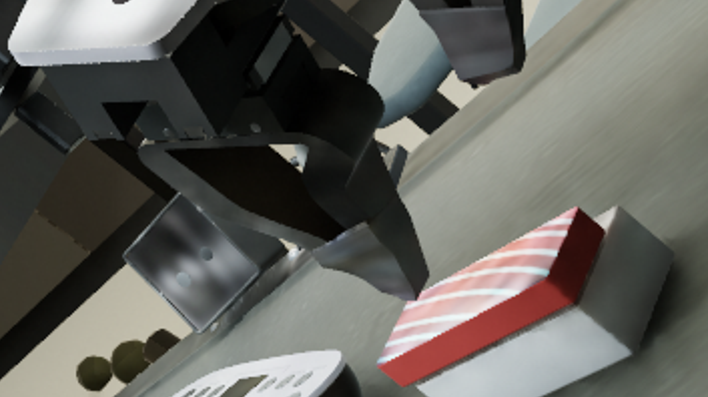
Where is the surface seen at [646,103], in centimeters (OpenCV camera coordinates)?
(9.0, -2.9, 65.9)

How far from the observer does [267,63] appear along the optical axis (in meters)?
0.44

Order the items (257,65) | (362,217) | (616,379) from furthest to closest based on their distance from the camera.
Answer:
(616,379)
(362,217)
(257,65)

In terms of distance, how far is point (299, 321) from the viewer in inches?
31.71

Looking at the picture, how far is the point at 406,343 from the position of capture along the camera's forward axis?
22.93 inches

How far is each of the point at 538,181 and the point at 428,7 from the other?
0.518ft

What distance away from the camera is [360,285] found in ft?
2.54

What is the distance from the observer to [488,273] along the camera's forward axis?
0.57 metres

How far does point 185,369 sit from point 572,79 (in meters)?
0.24

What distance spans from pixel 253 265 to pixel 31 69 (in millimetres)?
359

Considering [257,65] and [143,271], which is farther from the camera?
[143,271]

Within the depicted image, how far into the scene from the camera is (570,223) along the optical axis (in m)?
0.54

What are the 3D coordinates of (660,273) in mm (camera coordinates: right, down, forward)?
(80, 20, 558)

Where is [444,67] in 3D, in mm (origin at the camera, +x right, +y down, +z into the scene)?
(69, -100, 1626)

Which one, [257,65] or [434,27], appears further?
[434,27]

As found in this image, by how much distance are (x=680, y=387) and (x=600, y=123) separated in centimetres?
18.3

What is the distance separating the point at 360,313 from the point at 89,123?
31.6 centimetres

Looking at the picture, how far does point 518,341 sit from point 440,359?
0.089 feet

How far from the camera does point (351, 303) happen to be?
0.77m

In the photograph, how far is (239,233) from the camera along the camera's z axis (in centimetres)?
85.8

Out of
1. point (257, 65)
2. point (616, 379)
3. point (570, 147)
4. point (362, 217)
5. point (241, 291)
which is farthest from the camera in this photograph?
point (241, 291)

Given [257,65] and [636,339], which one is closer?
[257,65]

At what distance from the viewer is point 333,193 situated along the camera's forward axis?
46.6cm
